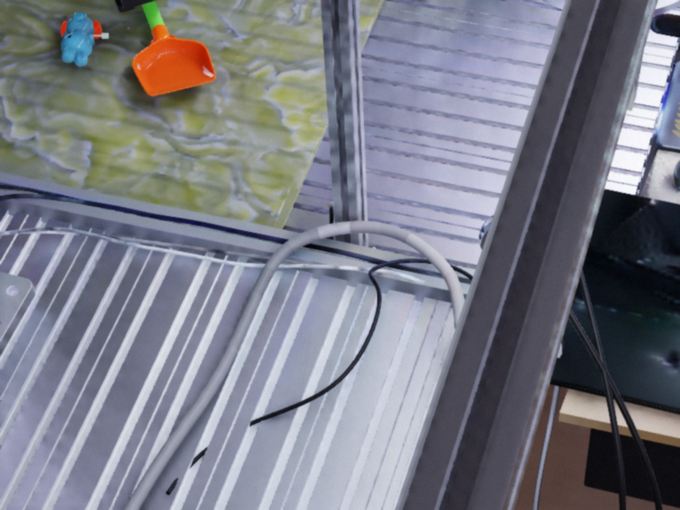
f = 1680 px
1. does the camera sit more than 4.1 m from the thick grey cable at (443, 266)
(yes/no)
no
2. Who's closer to the camera, the spot at (628, 185) or the spot at (96, 465)? Tell me briefly.
The spot at (96, 465), it seems.
3. Does the spot at (153, 28) sit beyond the 4 m mark from the camera? (yes/no)
no
4. From the camera's point of view, is the spot at (567, 131) or the spot at (425, 111) farther away? Tell me briefly.
Probably the spot at (425, 111).
5. Depth to the spot at (34, 191), please. Answer in meters. Answer in a sentence.
I'd estimate 2.0 m.
